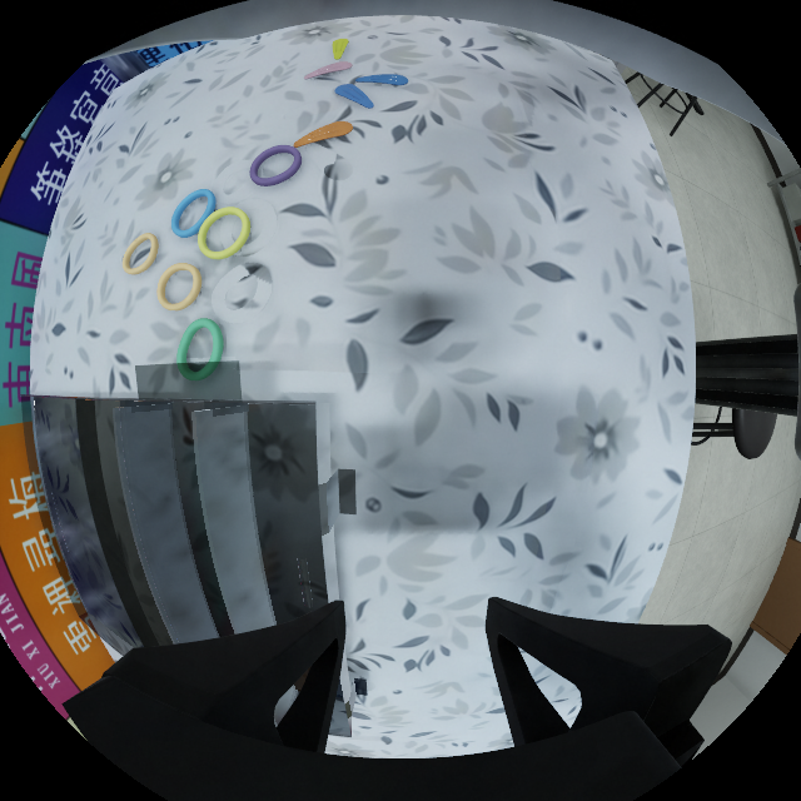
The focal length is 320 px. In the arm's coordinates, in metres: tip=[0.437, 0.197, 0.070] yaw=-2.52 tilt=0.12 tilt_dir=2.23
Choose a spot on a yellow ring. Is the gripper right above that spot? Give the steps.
Yellow ring: at (205, 224)
Where the gripper would land: (408, 502)
Error right in the picture ≈ -0.145 m
Error up in the picture ≈ 0.192 m
Picture right, in the arm's axes = (cos(yaw), sin(yaw)) = (cos(-2.52), sin(-2.52)) = (-0.813, -0.582)
Picture up, in the arm's axes = (-sin(yaw), cos(yaw)) = (0.582, -0.813)
Move = error right · picture right + error up · picture up = -0.145 · (-0.813, -0.582) + 0.192 · (0.582, -0.813) = (0.230, -0.072) m
Goal = tip + move = (0.437, 0.197) + (0.230, -0.072) = (0.667, 0.125) m
Length of the move = √(0.230² + (-0.072)²) = 0.241 m
Lined up (within 0.02 m)? 0.241 ≥ 0.02, so no
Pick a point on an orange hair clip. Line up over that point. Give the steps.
Orange hair clip: at (322, 132)
Where the gripper would land: (408, 502)
Error right in the picture ≈ -0.064 m
Error up in the picture ≈ 0.265 m
Picture right, in the arm's axes = (cos(yaw), sin(yaw)) = (cos(-2.52), sin(-2.52)) = (-0.813, -0.582)
Picture up, in the arm's axes = (-sin(yaw), cos(yaw)) = (0.582, -0.813)
Move = error right · picture right + error up · picture up = -0.064 · (-0.813, -0.582) + 0.265 · (0.582, -0.813) = (0.206, -0.178) m
Goal = tip + move = (0.437, 0.197) + (0.206, -0.178) = (0.643, 0.019) m
Length of the move = √(0.206² + (-0.178)²) = 0.272 m
Already lined up (within 0.02 m)? 0.272 ≥ 0.02, so no
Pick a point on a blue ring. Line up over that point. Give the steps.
Blue ring: at (177, 214)
Where the gripper would land: (408, 502)
Error right in the picture ≈ -0.178 m
Error up in the picture ≈ 0.210 m
Picture right, in the arm's axes = (cos(yaw), sin(yaw)) = (cos(-2.52), sin(-2.52)) = (-0.813, -0.582)
Picture up, in the arm's axes = (-sin(yaw), cos(yaw)) = (0.582, -0.813)
Move = error right · picture right + error up · picture up = -0.178 · (-0.813, -0.582) + 0.210 · (0.582, -0.813) = (0.267, -0.067) m
Goal = tip + move = (0.437, 0.197) + (0.267, -0.067) = (0.704, 0.130) m
Length of the move = √(0.267² + (-0.067)²) = 0.275 m
Already lined up (within 0.02 m)? 0.275 ≥ 0.02, so no
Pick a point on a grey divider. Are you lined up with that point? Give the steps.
Grey divider: at (218, 461)
Where the gripper would land: (408, 502)
Error right in the picture ≈ -0.105 m
Error up in the picture ≈ 0.035 m
Picture right, in the arm's axes = (cos(yaw), sin(yaw)) = (cos(-2.52), sin(-2.52)) = (-0.813, -0.582)
Picture up, in the arm's axes = (-sin(yaw), cos(yaw)) = (0.582, -0.813)
Move = error right · picture right + error up · picture up = -0.105 · (-0.813, -0.582) + 0.035 · (0.582, -0.813) = (0.106, 0.033) m
Goal = tip + move = (0.437, 0.197) + (0.106, 0.033) = (0.543, 0.230) m
Length of the move = √(0.106² + 0.033²) = 0.111 m
Lined up (within 0.02 m)? 0.111 ≥ 0.02, so no
